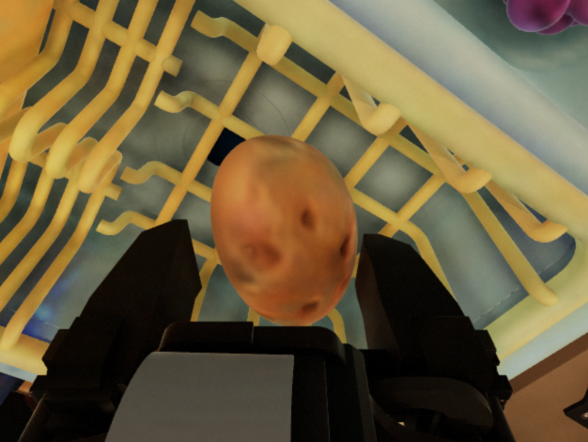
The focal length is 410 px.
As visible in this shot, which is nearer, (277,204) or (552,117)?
(552,117)

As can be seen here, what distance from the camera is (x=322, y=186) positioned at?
4.54 inches

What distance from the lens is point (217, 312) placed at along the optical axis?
0.548 ft

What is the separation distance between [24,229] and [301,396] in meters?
0.127

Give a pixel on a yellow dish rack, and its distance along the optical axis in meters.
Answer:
[511,177], 0.085 meters

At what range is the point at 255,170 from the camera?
108 millimetres

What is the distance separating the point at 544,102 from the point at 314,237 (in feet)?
0.204

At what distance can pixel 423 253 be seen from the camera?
14.8 centimetres

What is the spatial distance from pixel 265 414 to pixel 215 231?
8.7cm

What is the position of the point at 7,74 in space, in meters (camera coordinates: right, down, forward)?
(-0.071, -0.036, 0.103)

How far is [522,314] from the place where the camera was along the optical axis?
11.1cm

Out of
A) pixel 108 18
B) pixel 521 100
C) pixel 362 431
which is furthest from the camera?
pixel 108 18

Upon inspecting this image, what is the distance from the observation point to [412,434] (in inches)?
2.56

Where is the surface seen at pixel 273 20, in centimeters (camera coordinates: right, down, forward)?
(-0.3, -3.4, 6.9)

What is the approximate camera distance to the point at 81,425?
79 millimetres

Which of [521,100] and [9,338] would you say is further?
[9,338]

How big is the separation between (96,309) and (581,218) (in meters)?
0.110

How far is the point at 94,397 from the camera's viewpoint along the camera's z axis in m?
0.078
